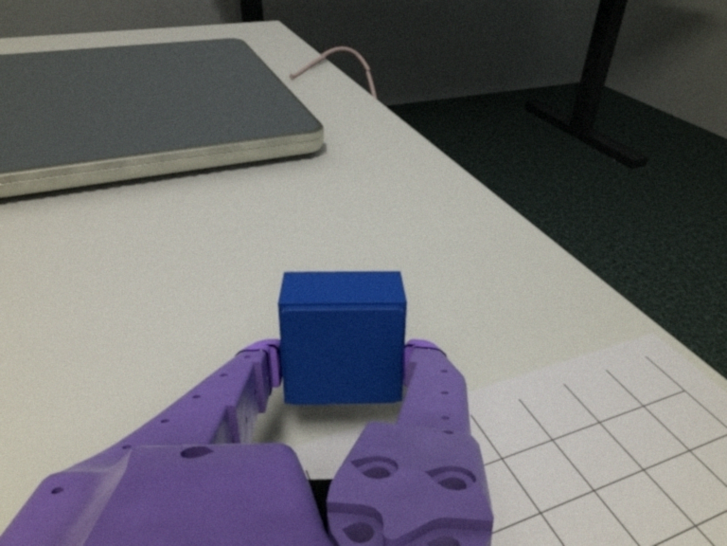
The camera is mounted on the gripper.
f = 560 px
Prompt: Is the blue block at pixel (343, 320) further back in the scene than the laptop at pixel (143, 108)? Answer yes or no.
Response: No.

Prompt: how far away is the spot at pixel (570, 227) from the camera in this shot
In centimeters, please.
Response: 169.7 centimeters.

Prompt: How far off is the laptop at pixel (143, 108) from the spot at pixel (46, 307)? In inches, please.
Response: 6.3 inches.

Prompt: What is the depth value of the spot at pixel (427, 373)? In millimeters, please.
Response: 126 millimeters.

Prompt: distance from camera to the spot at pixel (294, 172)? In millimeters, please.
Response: 298 millimeters.

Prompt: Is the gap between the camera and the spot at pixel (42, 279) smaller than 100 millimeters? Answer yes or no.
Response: No.

